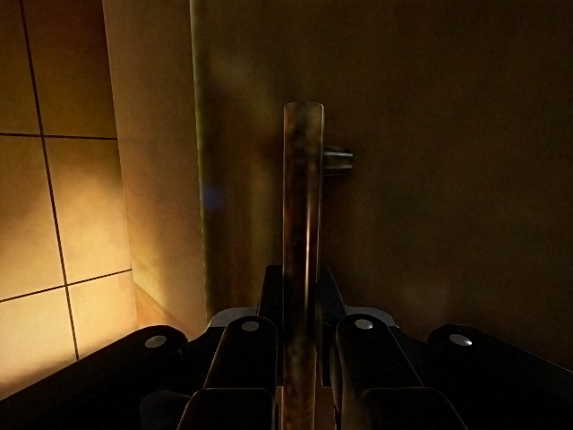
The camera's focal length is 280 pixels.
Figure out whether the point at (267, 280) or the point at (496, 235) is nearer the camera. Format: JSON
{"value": "point at (496, 235)"}
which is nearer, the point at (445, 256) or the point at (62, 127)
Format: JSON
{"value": "point at (445, 256)"}
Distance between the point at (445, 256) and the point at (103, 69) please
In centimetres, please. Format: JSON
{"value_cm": 85.7}
